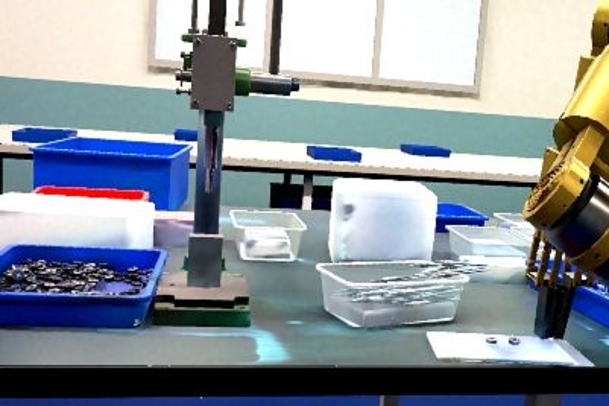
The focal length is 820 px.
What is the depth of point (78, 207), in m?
1.314
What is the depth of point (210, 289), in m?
1.069
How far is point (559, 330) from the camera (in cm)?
103.4
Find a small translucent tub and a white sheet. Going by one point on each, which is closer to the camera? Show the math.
Small translucent tub: at (252, 233), depth ≈ 141.1 cm
White sheet: at (547, 348), depth ≈ 101.9 cm
Comparison: 101.9 < 141.1
Closer: white sheet
